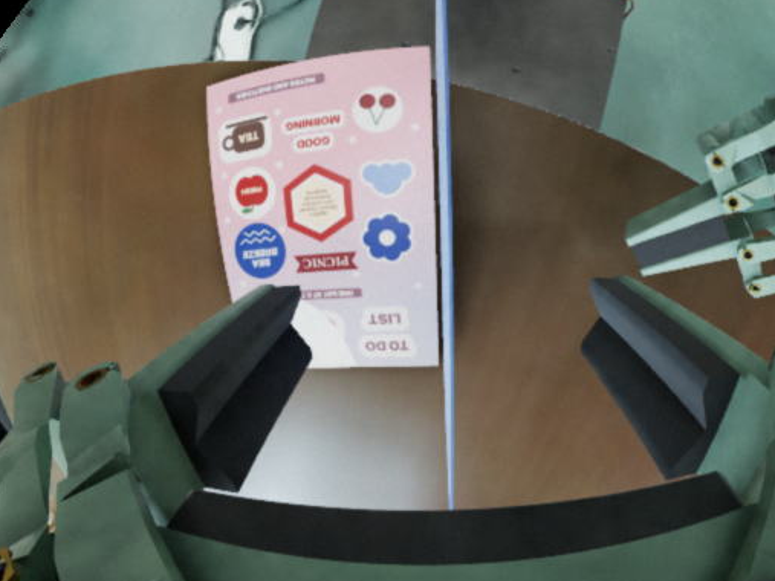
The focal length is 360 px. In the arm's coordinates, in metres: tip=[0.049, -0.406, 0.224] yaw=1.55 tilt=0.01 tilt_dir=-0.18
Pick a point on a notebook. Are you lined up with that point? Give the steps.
Notebook: pixel (367, 268)
Where the gripper would land: (440, 227)
Offset right in the image ≈ -0.049 m
Offset up in the image ≈ -0.023 m
Image right, in the arm's axes = (cos(yaw), sin(yaw)) = (cos(1.55), sin(1.55)) = (0.021, 1.000)
Image up, in the arm's axes = (-sin(yaw), cos(yaw)) = (-1.000, 0.021)
Move = offset right · image right + offset up · image up = -0.049 · (0.021, 1.000) + (-0.023) · (-1.000, 0.021) = (0.022, -0.049) m
New position = tip + move = (0.049, -0.406) + (0.022, -0.049) = (0.071, -0.455) m
Distance to move = √(0.022² + (-0.049)²) = 0.054 m
Lined up (within 0.02 m)? 0.054 ≥ 0.02, so no
